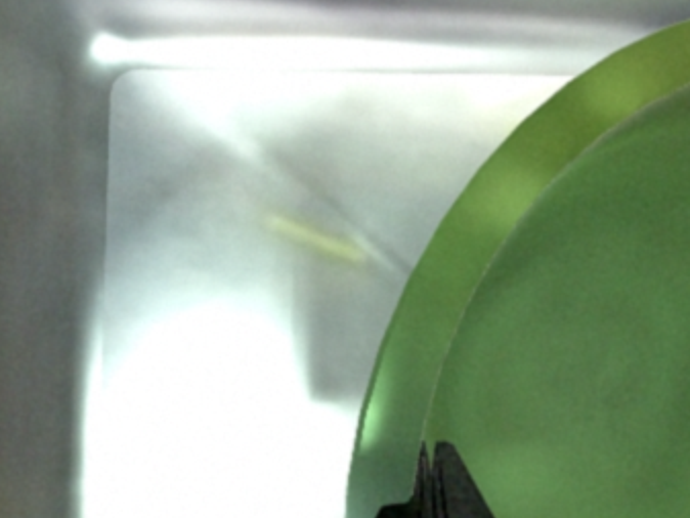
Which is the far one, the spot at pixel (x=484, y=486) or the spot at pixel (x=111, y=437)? The spot at pixel (x=111, y=437)
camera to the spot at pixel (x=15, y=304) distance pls 0.163 m
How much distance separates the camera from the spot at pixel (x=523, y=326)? 0.143 m
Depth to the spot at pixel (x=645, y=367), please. 0.141 m
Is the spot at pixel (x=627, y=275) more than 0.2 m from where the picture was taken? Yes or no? No
